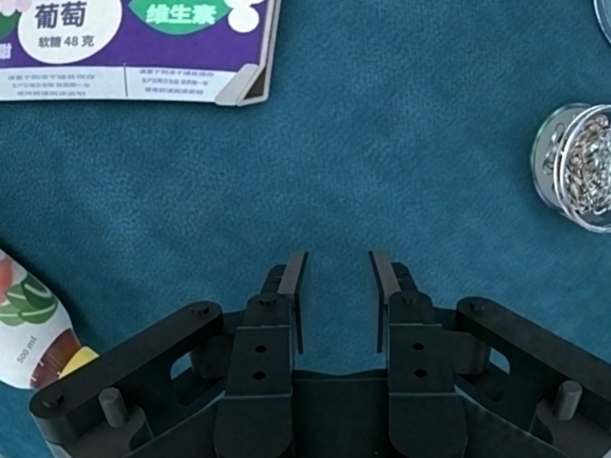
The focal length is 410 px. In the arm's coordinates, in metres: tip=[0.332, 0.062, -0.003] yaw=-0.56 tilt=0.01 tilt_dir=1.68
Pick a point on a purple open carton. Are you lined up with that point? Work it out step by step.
Purple open carton: at (217, 31)
Going straight down, the gripper lands at: (339, 234)
Gap right in the image ~ -0.049 m
Gap up in the image ~ 0.098 m
Image right, in the arm's axes = (cos(yaw), sin(yaw)) = (cos(-0.56), sin(-0.56)) = (0.847, -0.531)
Image up, in the arm's axes = (-sin(yaw), cos(yaw)) = (0.531, 0.847)
Move = gap right * image right + gap up * image up = -0.049 * (0.847, -0.531) + 0.098 * (0.531, 0.847) = (0.011, 0.109) m
Target = tip + move = (0.332, 0.062) + (0.011, 0.109) = (0.343, 0.171) m
Distance to move = sqrt(0.011**2 + 0.109**2) = 0.110 m
Lined up (within 0.02 m)? 0.110 >= 0.02, so no
